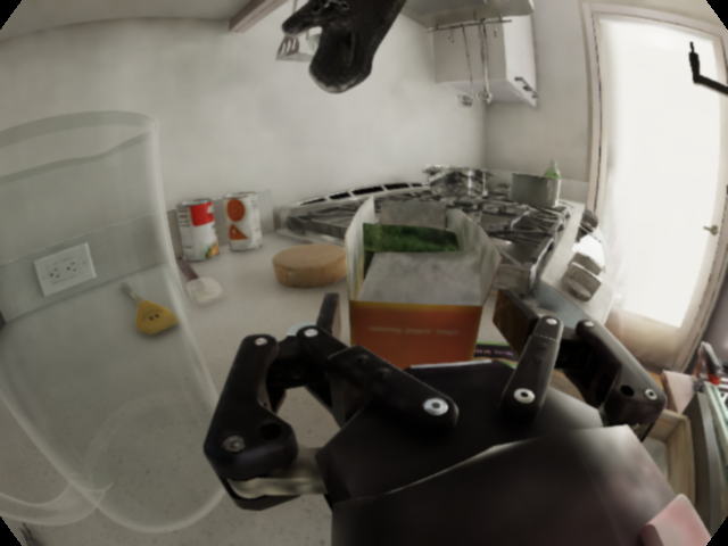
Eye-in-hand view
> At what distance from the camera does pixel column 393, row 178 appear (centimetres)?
104.6 cm
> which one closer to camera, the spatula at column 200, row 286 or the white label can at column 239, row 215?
the spatula
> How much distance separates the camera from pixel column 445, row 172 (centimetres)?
88.7 cm
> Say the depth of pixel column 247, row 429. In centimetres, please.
6.4 cm
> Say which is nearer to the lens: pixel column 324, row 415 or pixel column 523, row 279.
pixel column 324, row 415
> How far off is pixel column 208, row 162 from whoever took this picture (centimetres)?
56.5 cm
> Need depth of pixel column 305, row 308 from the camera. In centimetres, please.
35.8 cm
